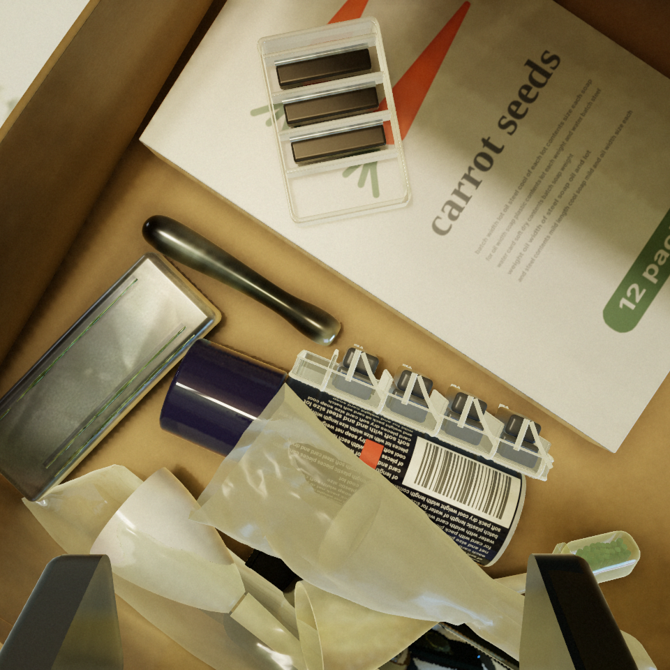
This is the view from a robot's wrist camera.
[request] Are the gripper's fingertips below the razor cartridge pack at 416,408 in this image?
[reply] Yes.
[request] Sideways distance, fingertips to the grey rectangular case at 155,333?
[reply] Left 6.2 centimeters.
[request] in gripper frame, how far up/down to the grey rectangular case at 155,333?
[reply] Down 2.2 centimeters.
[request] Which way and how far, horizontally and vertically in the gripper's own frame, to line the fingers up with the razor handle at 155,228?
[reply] Left 6.3 centimeters, up 1.1 centimeters.
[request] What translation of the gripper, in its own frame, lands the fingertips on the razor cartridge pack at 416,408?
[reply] Right 2.6 centimeters, down 3.8 centimeters, forward 13.5 centimeters.
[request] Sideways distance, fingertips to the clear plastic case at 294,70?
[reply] Left 1.3 centimeters.
